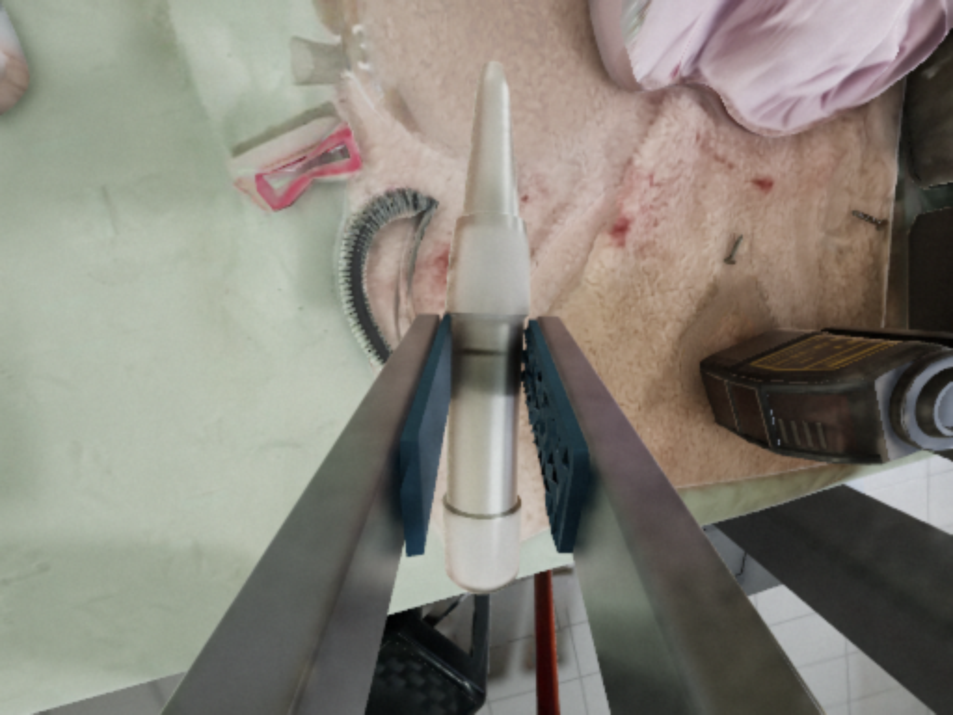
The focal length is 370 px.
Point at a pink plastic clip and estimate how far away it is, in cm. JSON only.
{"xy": [334, 142], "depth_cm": 22.7}
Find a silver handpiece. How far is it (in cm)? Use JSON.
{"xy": [486, 334], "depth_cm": 8.6}
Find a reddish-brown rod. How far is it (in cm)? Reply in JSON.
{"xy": [542, 630], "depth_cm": 79.8}
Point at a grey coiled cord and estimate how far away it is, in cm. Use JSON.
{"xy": [365, 222], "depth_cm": 22.5}
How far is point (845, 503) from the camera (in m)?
0.531
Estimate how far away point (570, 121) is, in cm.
24.0
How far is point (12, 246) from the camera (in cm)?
22.8
